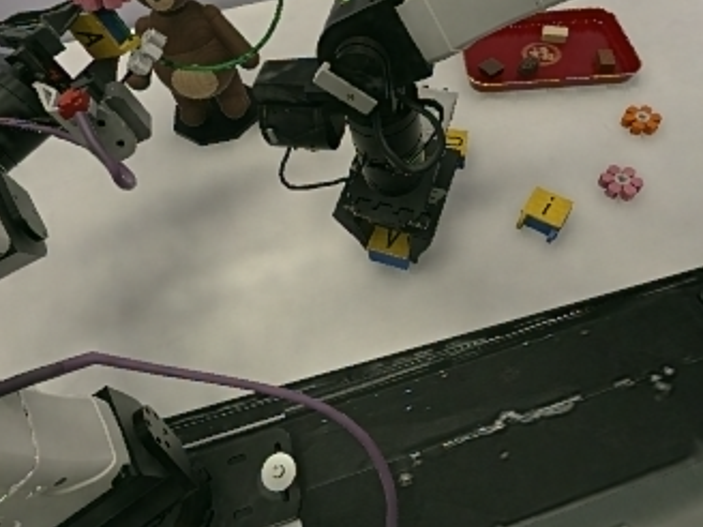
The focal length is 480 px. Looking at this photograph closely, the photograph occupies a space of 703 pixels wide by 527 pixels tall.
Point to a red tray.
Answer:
(579,58)

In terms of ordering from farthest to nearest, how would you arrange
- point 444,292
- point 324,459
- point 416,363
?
point 444,292 > point 416,363 > point 324,459

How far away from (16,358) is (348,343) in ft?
1.135

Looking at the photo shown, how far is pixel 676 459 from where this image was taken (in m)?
0.401

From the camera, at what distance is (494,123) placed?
613mm

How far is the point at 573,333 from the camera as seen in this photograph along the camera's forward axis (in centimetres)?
46.6

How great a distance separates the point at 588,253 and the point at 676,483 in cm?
21.6

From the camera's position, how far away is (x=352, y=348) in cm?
48.4

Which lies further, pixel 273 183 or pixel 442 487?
pixel 273 183

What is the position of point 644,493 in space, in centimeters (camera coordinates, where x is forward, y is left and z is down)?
(39.3, -23.5, 17.8)

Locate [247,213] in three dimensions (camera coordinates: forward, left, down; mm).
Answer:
(585, 124, -68)

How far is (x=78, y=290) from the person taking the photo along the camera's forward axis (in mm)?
558

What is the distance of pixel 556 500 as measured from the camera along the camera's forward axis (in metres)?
0.399

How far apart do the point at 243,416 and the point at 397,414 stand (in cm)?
14.7

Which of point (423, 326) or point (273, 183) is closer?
point (423, 326)

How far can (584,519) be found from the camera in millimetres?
391

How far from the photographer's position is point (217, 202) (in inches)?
23.58

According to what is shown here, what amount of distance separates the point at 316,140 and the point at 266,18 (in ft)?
1.879
